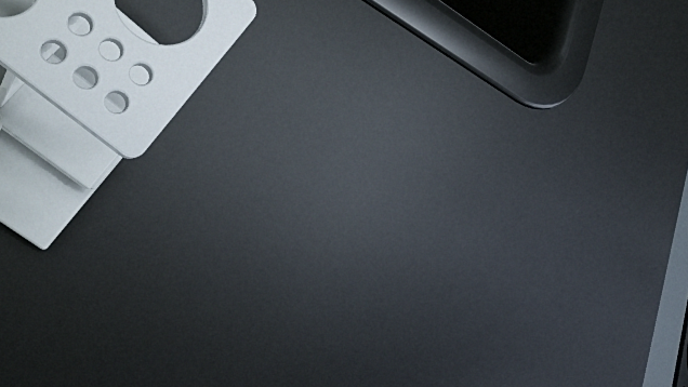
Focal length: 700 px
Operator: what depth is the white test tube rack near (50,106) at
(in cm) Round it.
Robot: 28
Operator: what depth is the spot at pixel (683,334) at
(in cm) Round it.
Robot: 52
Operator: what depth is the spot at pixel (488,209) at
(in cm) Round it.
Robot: 41
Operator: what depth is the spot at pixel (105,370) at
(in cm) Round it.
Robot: 30
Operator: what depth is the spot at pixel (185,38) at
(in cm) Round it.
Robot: 33
